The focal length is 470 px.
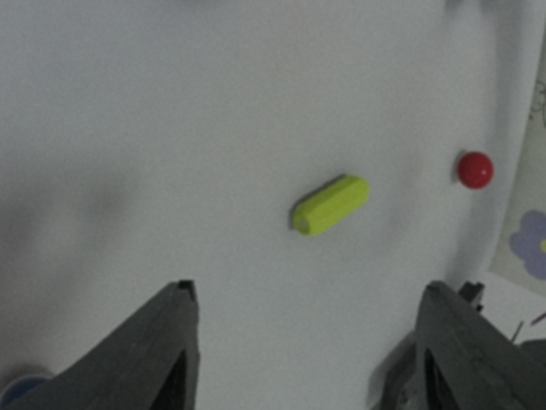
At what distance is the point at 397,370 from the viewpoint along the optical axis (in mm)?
443

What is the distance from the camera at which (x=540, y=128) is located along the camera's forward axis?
0.58 m

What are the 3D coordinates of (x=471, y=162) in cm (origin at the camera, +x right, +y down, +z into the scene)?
(17.3, -3.8, 38.6)

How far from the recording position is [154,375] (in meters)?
0.07

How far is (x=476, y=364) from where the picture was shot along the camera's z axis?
5.9 centimetres

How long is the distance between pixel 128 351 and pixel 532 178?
68.2 centimetres

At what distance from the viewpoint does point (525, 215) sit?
0.65 metres

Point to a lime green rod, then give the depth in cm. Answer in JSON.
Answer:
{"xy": [305, 217], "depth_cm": 24.2}

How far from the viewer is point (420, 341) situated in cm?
8.9

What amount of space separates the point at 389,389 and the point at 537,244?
378mm

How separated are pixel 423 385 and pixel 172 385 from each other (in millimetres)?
49

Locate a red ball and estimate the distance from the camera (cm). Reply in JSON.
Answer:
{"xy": [473, 164], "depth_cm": 38.5}

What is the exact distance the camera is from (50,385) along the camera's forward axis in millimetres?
56

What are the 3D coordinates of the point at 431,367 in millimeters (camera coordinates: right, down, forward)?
(30, 32, 84)

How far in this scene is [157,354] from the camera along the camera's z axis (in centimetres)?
7.1
